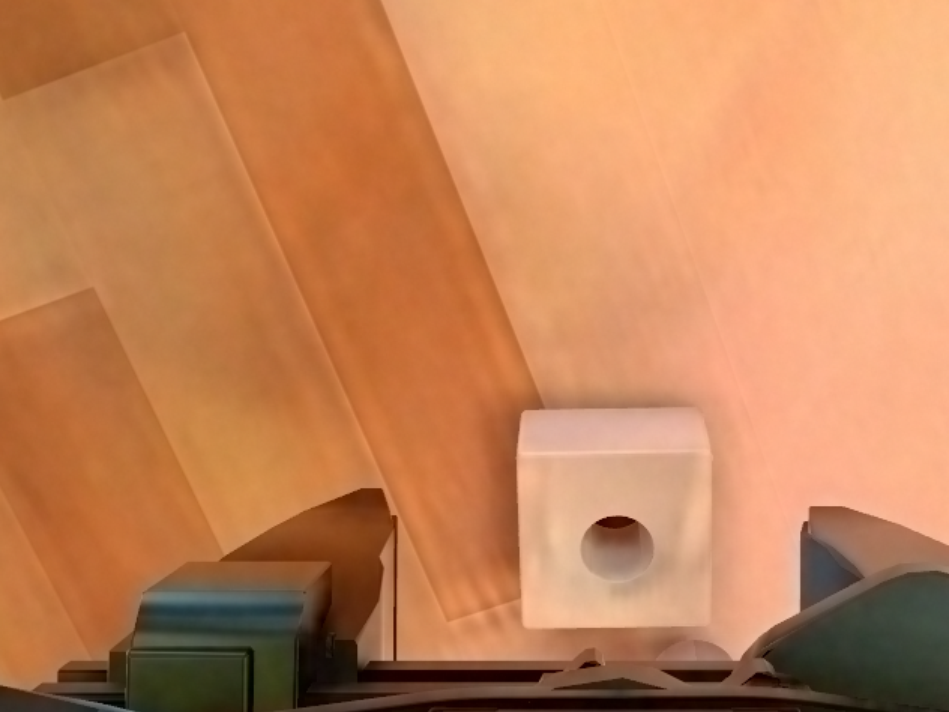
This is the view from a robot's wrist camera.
will need to grip the light wooden block at (566, 564), how wide is it
(Unit: inches) Roughly is fine.
1in

